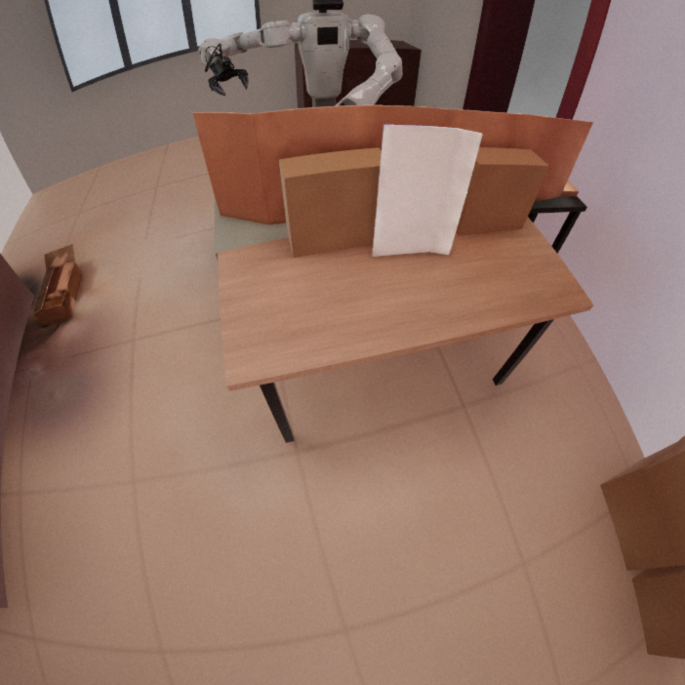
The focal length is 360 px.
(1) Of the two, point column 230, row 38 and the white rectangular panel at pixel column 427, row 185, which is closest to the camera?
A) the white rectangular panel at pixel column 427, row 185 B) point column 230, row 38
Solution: A
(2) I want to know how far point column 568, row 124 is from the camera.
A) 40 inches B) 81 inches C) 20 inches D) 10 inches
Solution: A
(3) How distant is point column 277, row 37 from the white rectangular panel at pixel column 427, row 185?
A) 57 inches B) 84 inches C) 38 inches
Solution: C
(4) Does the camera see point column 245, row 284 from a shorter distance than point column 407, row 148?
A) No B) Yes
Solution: A
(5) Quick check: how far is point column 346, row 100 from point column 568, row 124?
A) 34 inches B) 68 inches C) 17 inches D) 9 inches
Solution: A
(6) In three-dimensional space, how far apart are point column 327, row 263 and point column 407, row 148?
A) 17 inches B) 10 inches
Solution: A
